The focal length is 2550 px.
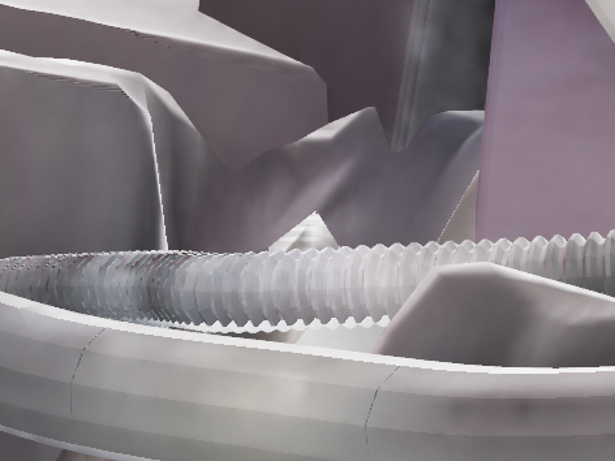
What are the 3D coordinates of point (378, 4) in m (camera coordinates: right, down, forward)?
(0.017, -0.053, 0.602)

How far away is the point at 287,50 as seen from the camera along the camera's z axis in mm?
654

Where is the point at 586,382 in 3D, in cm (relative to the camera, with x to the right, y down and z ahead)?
(4.1, 2.2, 36.9)

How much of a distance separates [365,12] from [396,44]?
0.02 m

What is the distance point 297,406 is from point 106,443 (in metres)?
0.04

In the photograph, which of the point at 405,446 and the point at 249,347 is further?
the point at 249,347

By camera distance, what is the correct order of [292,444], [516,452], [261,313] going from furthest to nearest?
[261,313] → [292,444] → [516,452]

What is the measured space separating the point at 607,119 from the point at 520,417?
16.9 centimetres

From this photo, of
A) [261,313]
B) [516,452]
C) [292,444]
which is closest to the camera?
[516,452]

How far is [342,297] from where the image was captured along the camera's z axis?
0.46 m

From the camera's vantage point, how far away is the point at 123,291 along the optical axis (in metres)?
0.50

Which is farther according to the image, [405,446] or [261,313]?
[261,313]

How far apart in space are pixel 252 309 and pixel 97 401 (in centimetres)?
4.4

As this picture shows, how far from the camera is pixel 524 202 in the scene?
54.4 centimetres

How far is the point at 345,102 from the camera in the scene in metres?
0.62

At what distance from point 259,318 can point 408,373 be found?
0.07 m

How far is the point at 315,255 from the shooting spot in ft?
1.52

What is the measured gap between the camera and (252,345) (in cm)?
42.3

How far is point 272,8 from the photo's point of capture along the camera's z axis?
2.180 feet

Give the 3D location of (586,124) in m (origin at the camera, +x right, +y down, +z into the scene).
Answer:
(0.059, -0.022, 0.534)

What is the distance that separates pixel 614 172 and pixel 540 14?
0.125ft

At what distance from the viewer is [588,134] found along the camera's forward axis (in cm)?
53.3

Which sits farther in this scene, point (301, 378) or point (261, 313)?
point (261, 313)
